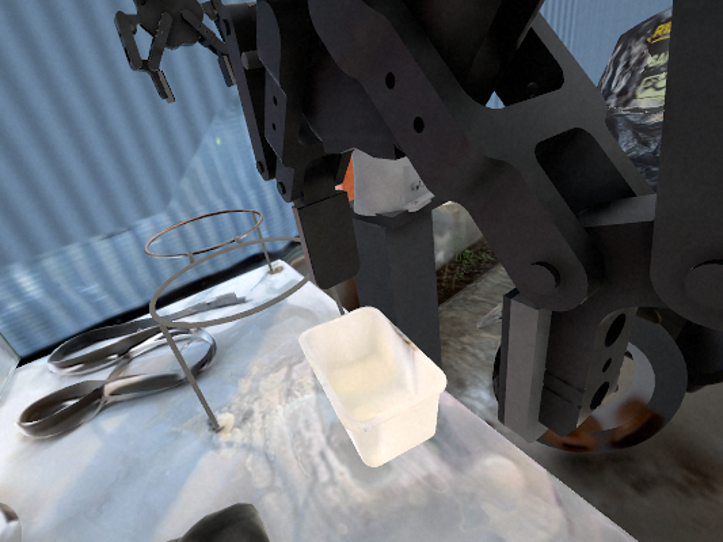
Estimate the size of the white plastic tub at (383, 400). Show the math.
Physical span ≈ 13.4 cm
Edges: (346, 313), (418, 443)
Span in the image = √((418 - 346)² + (443 - 313)²) = 149 px
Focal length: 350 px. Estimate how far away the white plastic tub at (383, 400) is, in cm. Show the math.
Depth = focal length × physical span / span in the image = 350 × 13.4 / 149 = 31.5 cm
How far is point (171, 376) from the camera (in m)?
0.40
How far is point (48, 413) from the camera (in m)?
0.40
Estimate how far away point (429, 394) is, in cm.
25.4
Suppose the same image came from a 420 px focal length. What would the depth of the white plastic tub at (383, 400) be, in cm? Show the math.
Depth = focal length × physical span / span in the image = 420 × 13.4 / 149 = 37.8 cm
